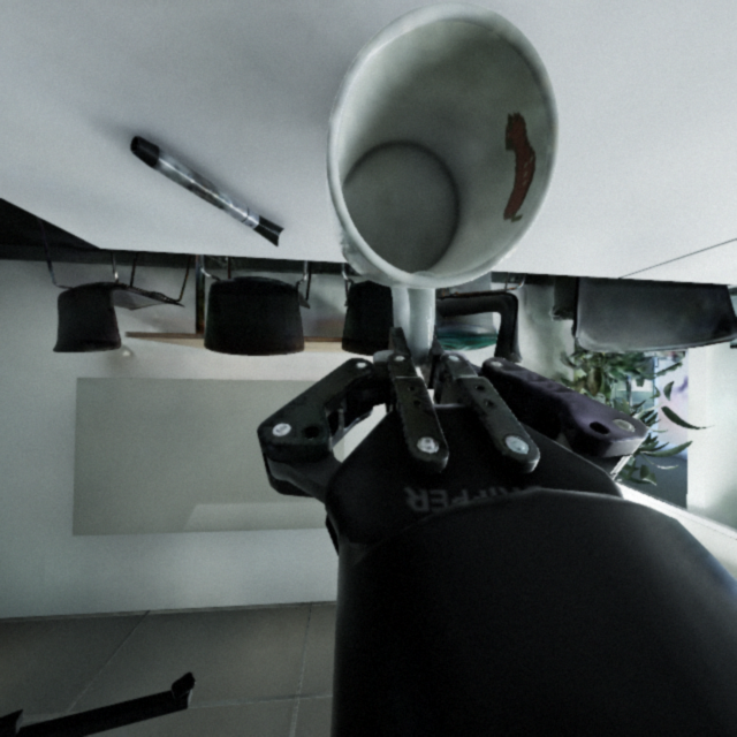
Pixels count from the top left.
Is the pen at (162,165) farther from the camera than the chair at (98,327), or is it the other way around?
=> The chair
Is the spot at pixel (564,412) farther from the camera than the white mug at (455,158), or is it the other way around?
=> The white mug at (455,158)
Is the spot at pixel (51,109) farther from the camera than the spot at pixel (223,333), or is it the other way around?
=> The spot at pixel (223,333)
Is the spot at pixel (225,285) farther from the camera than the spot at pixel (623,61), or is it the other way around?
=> The spot at pixel (225,285)
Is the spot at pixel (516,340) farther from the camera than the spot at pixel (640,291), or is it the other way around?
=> The spot at pixel (516,340)
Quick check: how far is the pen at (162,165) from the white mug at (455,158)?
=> Around 19.9 centimeters
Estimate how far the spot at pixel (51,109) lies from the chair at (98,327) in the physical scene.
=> Around 166.9 centimeters
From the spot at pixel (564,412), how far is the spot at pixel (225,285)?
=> Around 146.0 centimeters
